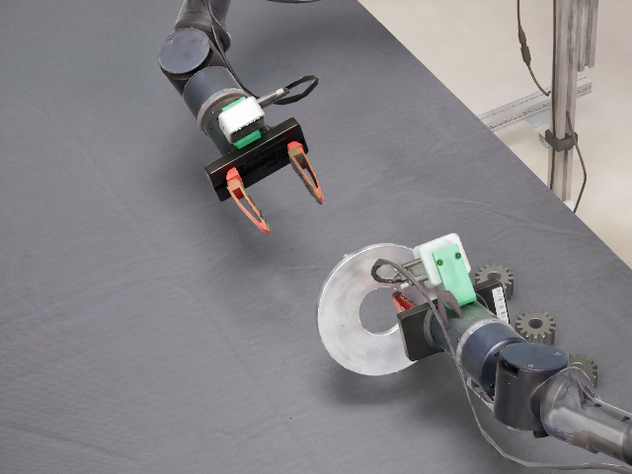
how far is point 542,170 from point 263,452 in real life They're about 1.79m apart.
how far point 628,254 from point 36,135 Approximately 1.44m.
Judging from the image, how far is point 454,399 from point 145,40? Looks like 0.75m.
How far is point 30,142 from where the picture was taken? The camera is 2.11m from point 30,142.
What's the distance to point 263,452 from the camera position? Roughly 1.72m.
Point 454,399 or point 542,170: which one is nearer the camera? Looks like point 454,399.
What is the depth value of point 628,254? Its depth is about 3.20m.
